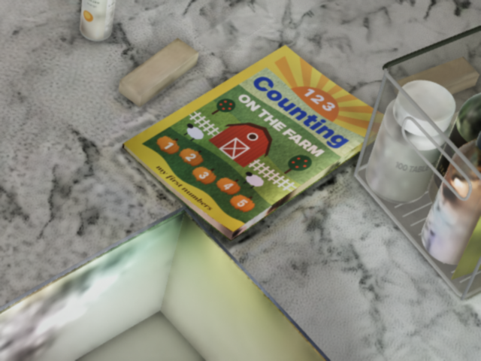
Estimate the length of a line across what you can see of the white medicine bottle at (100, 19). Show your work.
Actual size ≈ 2.8 cm
Edges: (80, 18), (112, 21)
Size in pixels = √((112 − 80)² + (21 − 18)²) = 32 px
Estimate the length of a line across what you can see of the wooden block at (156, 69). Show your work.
Actual size ≈ 2.8 cm
Edges: (148, 58), (168, 84)
Size in pixels = √((168 − 148)² + (84 − 58)²) = 33 px
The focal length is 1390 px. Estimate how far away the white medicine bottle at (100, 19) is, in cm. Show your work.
Distance from the camera = focal length × actual size / size in pixels = 1390 × 2.8 / 32 = 121.6 cm
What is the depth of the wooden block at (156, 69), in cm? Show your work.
Distance from the camera = focal length × actual size / size in pixels = 1390 × 2.8 / 33 = 117.9 cm
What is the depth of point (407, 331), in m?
1.064
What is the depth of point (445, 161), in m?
1.104
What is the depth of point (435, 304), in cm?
108.5
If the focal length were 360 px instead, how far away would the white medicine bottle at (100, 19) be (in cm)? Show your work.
Distance from the camera = focal length × actual size / size in pixels = 360 × 2.8 / 32 = 31.5 cm
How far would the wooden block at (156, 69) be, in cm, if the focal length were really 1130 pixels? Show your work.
Distance from the camera = focal length × actual size / size in pixels = 1130 × 2.8 / 33 = 95.9 cm
